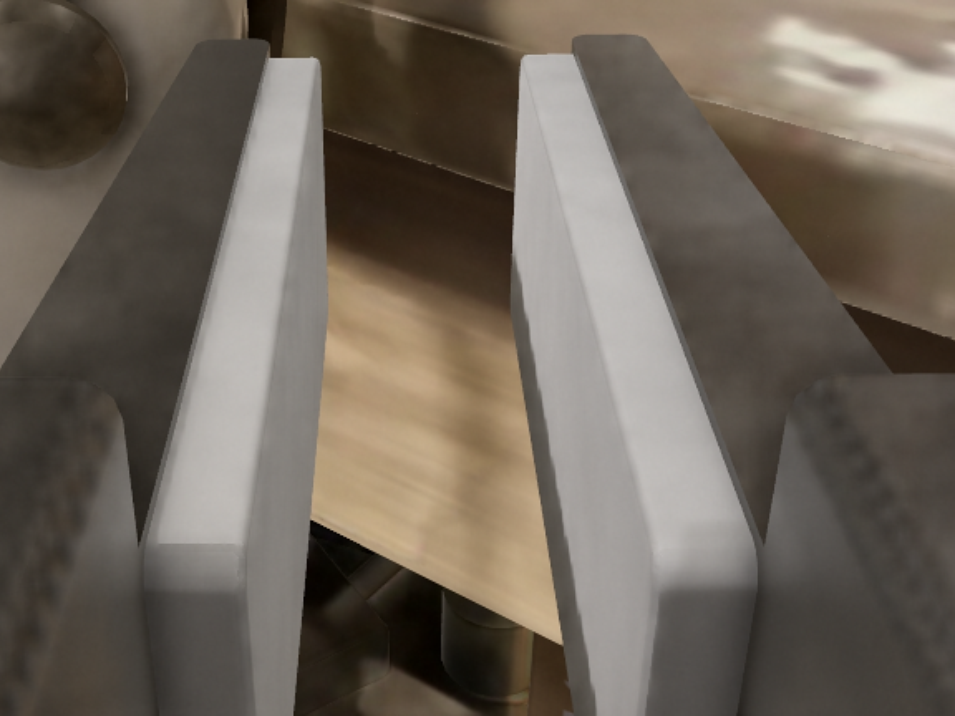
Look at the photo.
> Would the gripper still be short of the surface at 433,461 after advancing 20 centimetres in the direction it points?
no
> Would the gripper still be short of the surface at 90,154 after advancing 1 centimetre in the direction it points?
yes
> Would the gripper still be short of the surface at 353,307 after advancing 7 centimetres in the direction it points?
yes
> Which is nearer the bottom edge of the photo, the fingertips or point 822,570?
point 822,570
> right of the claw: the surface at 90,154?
no
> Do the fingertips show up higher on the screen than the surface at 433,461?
yes
